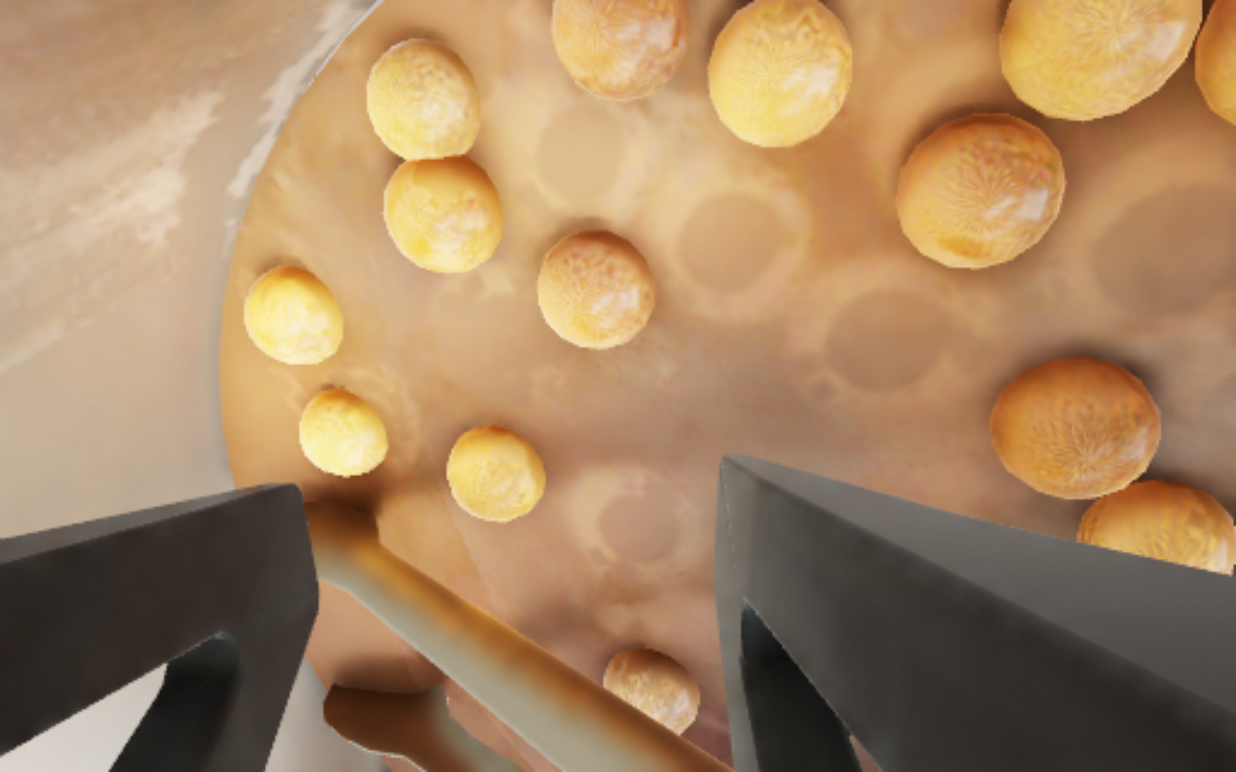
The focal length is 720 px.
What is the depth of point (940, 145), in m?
0.121
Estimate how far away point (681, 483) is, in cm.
17.4
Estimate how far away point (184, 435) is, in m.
0.212
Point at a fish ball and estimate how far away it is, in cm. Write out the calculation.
Pixel: (592, 271)
Edges: (596, 229), (596, 346)
Size in the image = 346 − 229 = 117 px
True size ≈ 2.5 cm
Depth = focal length × true size / size in the image = 720 × 2.5 / 117 = 15.4 cm
